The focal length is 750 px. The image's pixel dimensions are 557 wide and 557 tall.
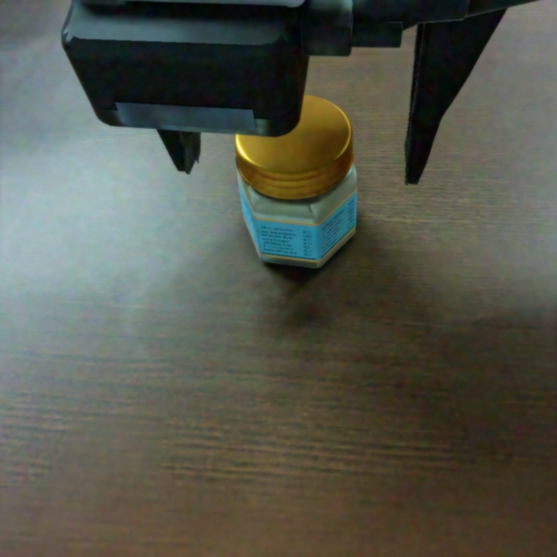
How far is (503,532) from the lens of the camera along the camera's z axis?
0.22 meters

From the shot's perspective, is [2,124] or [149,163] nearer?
[149,163]

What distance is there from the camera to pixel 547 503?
0.22 metres

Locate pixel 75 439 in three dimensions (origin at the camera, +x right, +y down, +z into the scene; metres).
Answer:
(-0.067, 0.053, 0.246)

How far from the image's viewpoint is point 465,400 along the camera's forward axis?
244 mm

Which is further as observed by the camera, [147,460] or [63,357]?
[63,357]

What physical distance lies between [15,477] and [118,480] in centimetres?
3.4

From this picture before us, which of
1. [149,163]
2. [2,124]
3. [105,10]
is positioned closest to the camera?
[105,10]

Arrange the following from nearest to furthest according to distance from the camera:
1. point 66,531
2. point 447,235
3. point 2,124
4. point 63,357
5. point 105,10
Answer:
point 105,10 → point 66,531 → point 63,357 → point 447,235 → point 2,124

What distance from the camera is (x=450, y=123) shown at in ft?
1.06

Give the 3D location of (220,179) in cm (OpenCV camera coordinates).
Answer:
(-2.4, -4.1, 31.1)

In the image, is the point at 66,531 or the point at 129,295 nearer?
the point at 66,531

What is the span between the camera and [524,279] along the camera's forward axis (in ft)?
0.89

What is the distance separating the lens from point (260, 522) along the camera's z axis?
22.5 cm

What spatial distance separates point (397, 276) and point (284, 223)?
48mm

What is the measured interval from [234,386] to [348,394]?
0.04 m

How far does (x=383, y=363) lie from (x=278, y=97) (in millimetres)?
138

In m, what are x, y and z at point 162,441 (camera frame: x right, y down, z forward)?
(-0.038, 0.053, 0.243)

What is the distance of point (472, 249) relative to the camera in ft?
0.92

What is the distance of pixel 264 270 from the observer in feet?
0.92

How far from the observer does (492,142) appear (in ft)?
1.03

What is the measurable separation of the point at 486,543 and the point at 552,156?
163 millimetres

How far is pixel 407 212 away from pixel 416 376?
2.86 inches
